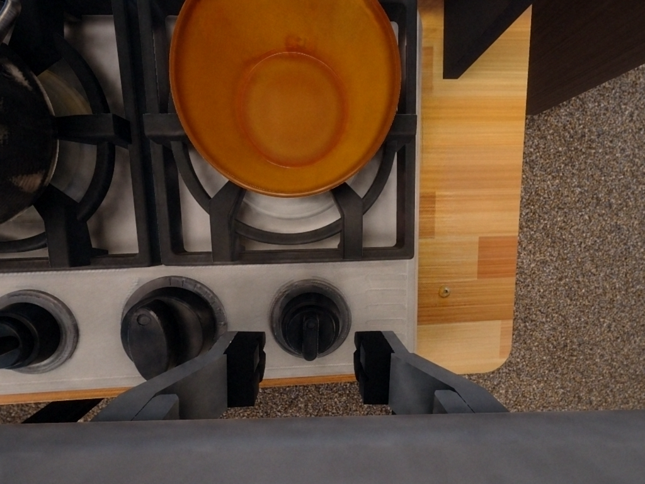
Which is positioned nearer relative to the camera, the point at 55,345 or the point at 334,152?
the point at 334,152

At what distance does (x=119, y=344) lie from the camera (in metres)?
0.13

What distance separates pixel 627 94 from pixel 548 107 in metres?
0.32

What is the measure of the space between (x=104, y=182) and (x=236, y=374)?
11.2cm

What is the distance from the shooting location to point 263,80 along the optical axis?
0.10 m

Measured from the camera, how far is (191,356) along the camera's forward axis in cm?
11.6

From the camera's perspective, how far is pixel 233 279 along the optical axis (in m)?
0.13

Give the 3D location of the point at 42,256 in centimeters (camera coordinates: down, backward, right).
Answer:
(0.8, -12.0, -15.5)

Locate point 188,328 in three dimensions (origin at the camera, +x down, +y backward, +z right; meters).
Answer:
(0.046, -0.115, -0.071)

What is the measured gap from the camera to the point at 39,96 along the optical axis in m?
0.09

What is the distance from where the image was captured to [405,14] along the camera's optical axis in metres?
0.11

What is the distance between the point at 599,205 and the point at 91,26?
3.900ft

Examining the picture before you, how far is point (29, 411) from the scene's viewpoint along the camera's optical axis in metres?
0.68

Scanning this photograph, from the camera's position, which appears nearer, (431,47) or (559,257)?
(431,47)

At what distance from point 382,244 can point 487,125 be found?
0.10 m

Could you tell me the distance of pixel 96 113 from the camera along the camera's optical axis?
10.1cm

